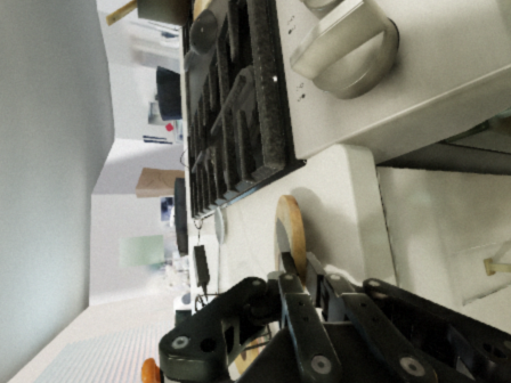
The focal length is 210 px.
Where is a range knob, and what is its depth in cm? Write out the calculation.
Pixel: (337, 54)
Edge pixels: (320, 20), (376, 85)
Size in pixels = √((376 − 320)² + (85 − 20)²) = 86 px
Actual size ≈ 5.4 cm
Distance from the camera = focal length × actual size / size in pixels = 210 × 5.4 / 86 = 13.2 cm
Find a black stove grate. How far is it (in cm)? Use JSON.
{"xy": [272, 139], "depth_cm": 20.5}
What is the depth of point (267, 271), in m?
0.28
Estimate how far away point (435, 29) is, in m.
0.12
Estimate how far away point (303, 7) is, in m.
0.19
